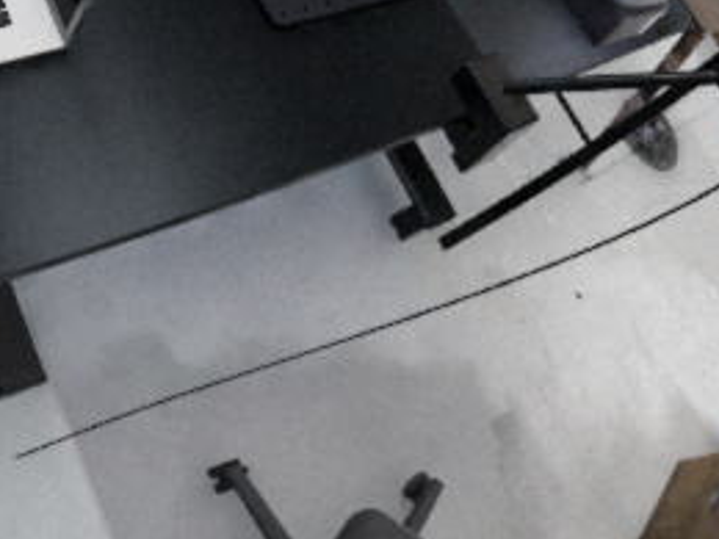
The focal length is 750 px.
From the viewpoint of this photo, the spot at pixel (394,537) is 78.4 centimetres away.
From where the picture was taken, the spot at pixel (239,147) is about 58.3 centimetres away.
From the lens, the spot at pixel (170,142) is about 55.9 centimetres away.
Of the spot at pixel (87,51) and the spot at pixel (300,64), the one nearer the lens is the spot at pixel (87,51).
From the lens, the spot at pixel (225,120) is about 58.6 centimetres away.
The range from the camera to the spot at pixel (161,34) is 58.7 centimetres.
